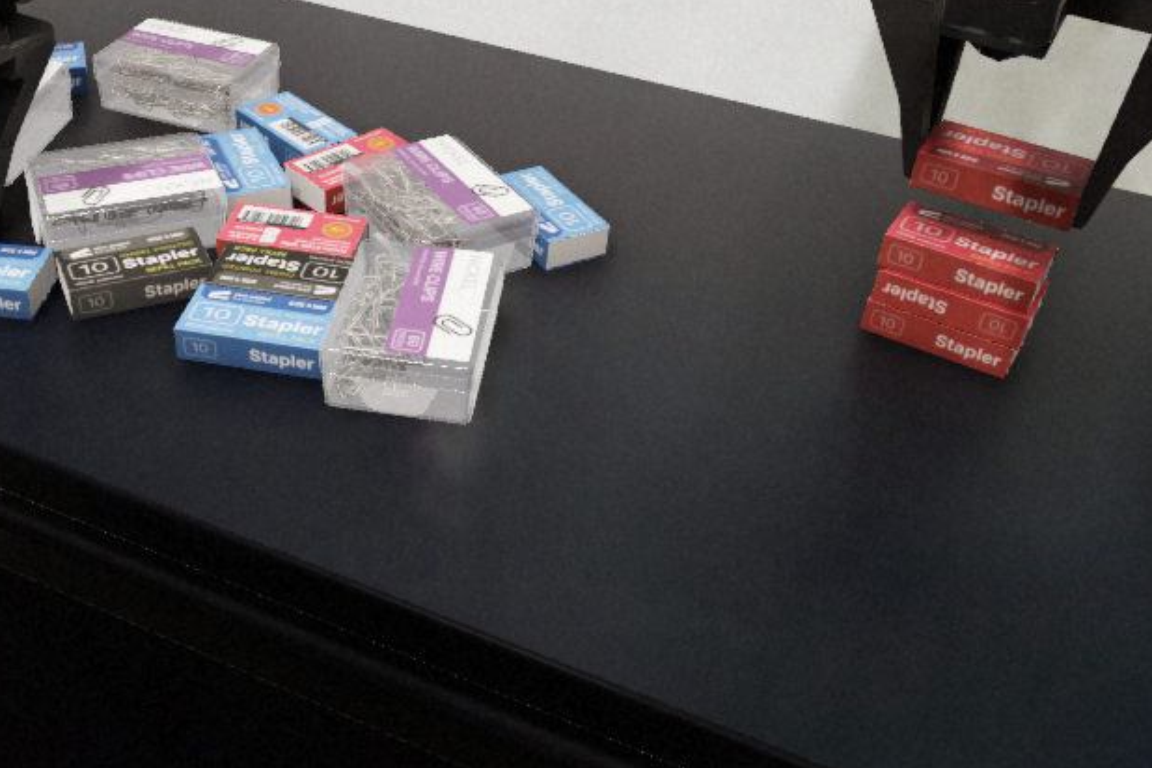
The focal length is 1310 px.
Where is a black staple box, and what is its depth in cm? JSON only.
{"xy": [127, 263], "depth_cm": 46.1}
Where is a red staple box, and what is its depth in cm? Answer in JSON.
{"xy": [1063, 176], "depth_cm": 41.1}
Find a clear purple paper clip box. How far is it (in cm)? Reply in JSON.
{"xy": [226, 64], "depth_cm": 56.3}
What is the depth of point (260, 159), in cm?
52.3
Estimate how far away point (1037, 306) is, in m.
0.439
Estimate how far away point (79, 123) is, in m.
0.570
